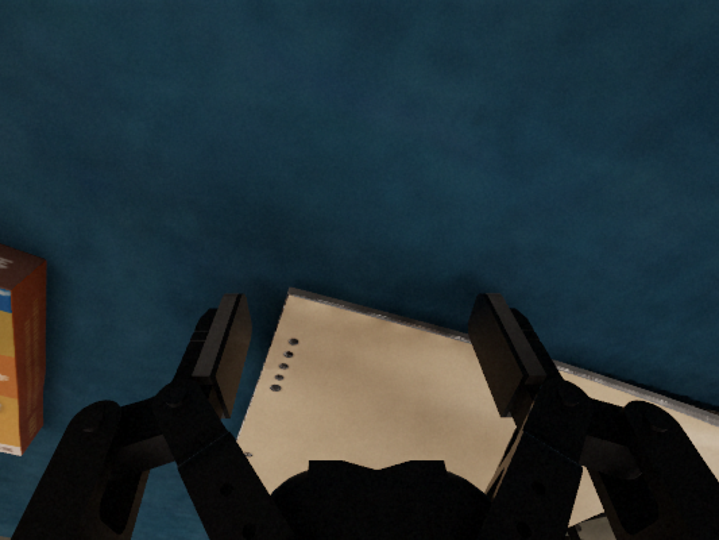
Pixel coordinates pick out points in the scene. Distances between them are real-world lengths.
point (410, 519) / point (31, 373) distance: 19.5 centimetres.
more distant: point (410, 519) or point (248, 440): Point (248, 440).
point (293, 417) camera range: 19.9 centimetres.
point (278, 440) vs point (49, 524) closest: Point (49, 524).
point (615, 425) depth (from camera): 9.4 centimetres.
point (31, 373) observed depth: 16.1 centimetres.
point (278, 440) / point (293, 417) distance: 3.0 centimetres.
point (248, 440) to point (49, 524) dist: 16.2 centimetres.
